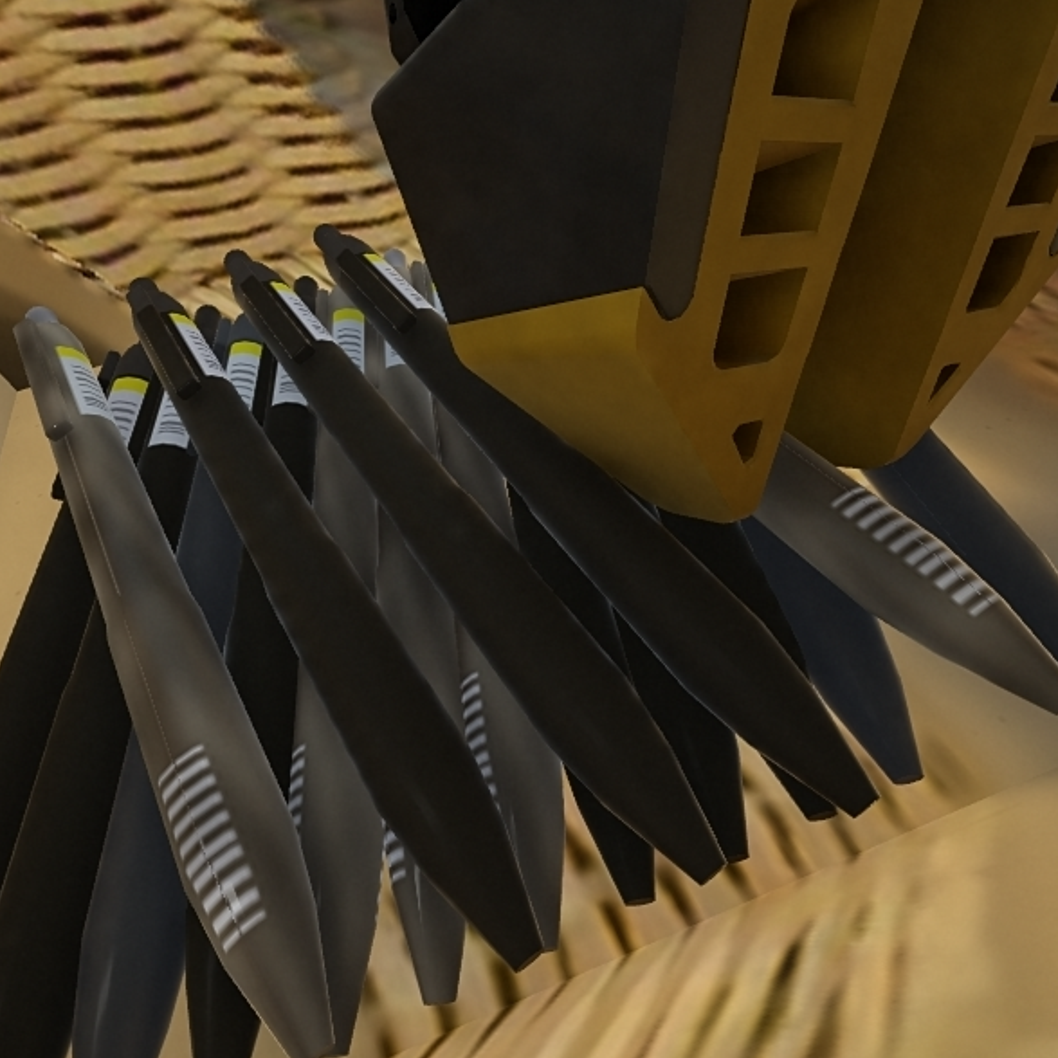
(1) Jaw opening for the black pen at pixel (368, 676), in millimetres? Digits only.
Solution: 11
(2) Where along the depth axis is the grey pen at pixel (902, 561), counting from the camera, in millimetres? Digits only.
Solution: 73
